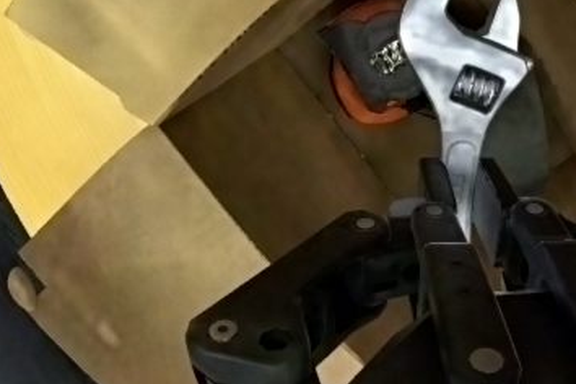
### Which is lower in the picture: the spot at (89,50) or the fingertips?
the fingertips

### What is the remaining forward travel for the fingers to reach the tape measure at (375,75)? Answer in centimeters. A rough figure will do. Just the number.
17

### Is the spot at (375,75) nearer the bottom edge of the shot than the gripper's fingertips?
no

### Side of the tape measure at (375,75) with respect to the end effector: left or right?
left

